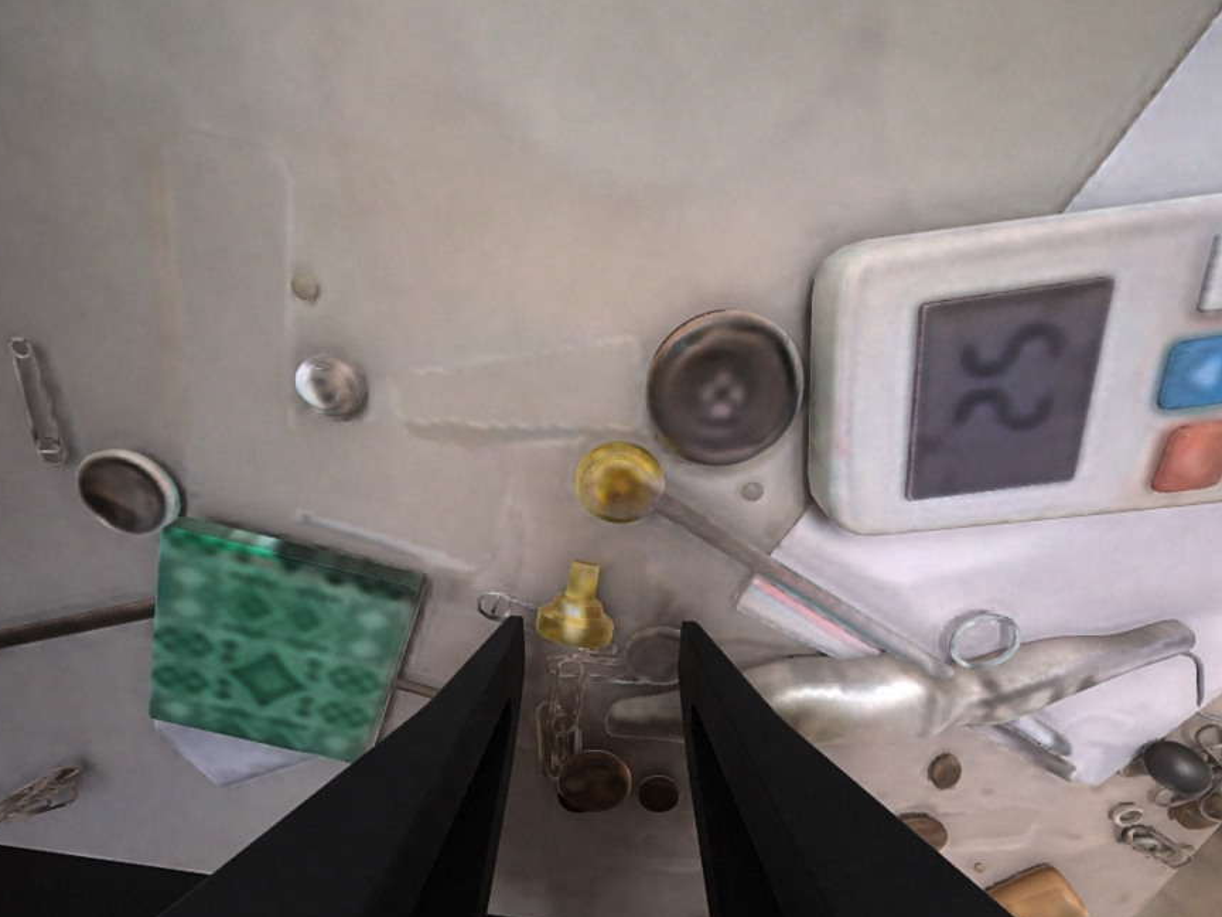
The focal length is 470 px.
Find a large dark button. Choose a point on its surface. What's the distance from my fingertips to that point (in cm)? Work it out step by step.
Where the fingertips would meet: at (601, 642), depth: about 10.2 cm
Large dark button: at (722, 355), depth: about 9.5 cm
Ahead = object depth - fingertip depth = 9.5 - 10.2 = -0.7 cm
Right of the fingertips: about 2.4 cm
Down from the fingertips: about -6.0 cm
Total distance = sqrt(ahead^2 + right^2 + down^2) = sqrt((-0.7)^2 + 2.4^2 + (-6.0)^2) = 6.5 cm
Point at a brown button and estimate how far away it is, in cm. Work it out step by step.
Location: (583, 781)
Opposite edges: (557, 781), (630, 781)
Apparent size = 630 - 557 = 73 px
Actual size: about 2.0 cm
Depth = focal length * actual size / apparent size = 470 * 2.0 / 73 = 12.9 cm
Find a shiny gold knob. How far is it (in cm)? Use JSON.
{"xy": [576, 623], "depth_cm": 10.3}
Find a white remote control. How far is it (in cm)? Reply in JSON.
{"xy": [905, 347], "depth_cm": 7.9}
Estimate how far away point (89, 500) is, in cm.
11.0
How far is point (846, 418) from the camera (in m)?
0.085
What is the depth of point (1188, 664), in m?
0.120
